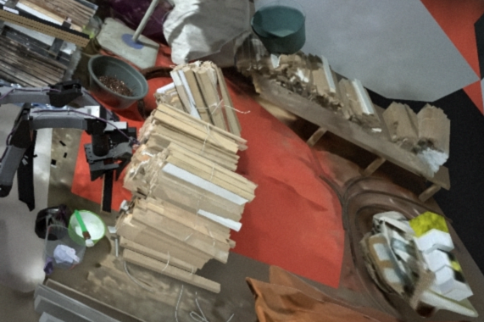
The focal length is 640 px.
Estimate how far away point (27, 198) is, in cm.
244.7
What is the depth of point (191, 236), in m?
2.618
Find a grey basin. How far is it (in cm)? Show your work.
Position in the image: (108, 63)
Edges: (88, 64), (139, 99)
Size in the image = √((139 − 88)² + (99 − 64)²) = 62 px
Real size ≈ 29.2 cm
Distance = focal length × real size ÷ size in the image = 640 × 29.2 ÷ 62 = 301.4 cm
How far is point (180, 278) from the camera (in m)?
2.594
